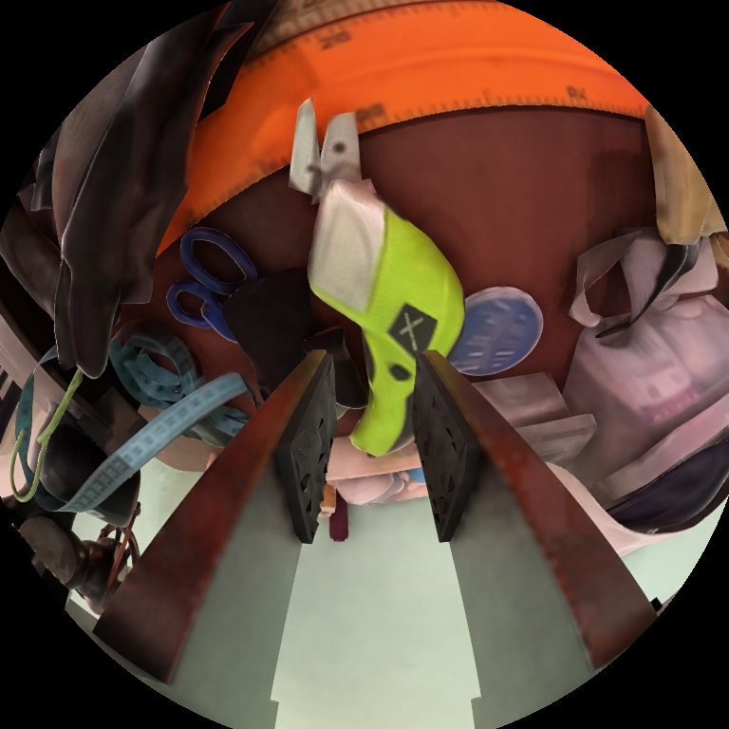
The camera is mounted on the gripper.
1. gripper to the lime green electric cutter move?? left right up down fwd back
Left: 1.0 cm / up: 3.9 cm / forward: 2.7 cm
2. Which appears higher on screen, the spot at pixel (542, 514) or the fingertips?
The fingertips
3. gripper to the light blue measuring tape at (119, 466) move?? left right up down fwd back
Left: 15.9 cm / down: 6.4 cm / forward: 0.8 cm
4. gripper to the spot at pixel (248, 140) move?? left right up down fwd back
Left: 5.3 cm / up: 9.8 cm / forward: 3.2 cm
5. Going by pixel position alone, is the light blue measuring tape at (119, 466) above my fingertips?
No
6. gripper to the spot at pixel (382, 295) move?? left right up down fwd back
Right: 0.3 cm / up: 2.5 cm / forward: 3.4 cm
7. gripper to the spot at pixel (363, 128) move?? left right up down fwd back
Left: 0.4 cm / up: 9.7 cm / forward: 3.3 cm
